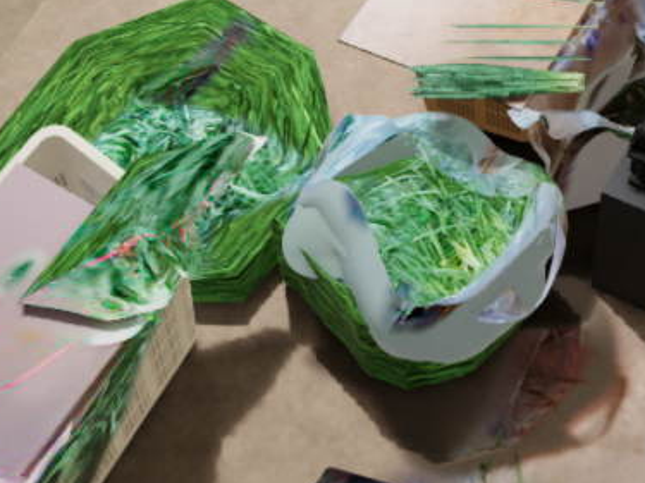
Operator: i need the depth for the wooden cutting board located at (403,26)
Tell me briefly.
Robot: It's 3.25 m away.
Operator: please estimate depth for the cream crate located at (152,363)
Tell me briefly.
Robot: Approximately 3.13 m.
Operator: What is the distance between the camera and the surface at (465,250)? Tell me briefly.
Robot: 3.07 m from the camera.
